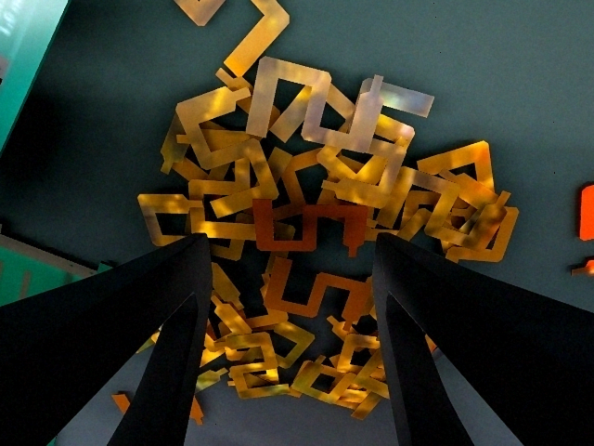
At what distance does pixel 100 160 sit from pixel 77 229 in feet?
0.073

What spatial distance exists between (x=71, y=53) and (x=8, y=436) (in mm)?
83

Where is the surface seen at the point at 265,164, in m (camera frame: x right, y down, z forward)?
(-0.007, -0.014, 0.092)

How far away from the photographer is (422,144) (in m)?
0.096

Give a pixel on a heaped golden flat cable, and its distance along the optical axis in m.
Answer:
(214, 99), 0.086 m

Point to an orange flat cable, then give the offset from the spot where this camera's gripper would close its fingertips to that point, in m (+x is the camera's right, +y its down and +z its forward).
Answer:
(352,225), offset (0.015, -0.007, 0.007)

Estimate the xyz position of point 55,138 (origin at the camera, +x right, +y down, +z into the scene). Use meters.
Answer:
(-0.059, -0.020, 0.096)

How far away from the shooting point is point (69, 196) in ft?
0.336

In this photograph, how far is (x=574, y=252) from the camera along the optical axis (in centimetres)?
10.8

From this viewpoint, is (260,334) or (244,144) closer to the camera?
(244,144)

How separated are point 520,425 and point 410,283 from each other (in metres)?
0.030

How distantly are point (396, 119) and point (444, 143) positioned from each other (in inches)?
0.52

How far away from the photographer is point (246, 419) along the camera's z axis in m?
0.139

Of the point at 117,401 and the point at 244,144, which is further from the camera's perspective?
the point at 117,401

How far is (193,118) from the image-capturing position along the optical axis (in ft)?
0.287

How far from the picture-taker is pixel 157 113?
0.093 m

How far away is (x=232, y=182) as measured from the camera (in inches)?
3.76

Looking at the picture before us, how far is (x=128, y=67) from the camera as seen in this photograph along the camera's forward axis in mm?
88

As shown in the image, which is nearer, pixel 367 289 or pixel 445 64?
pixel 445 64
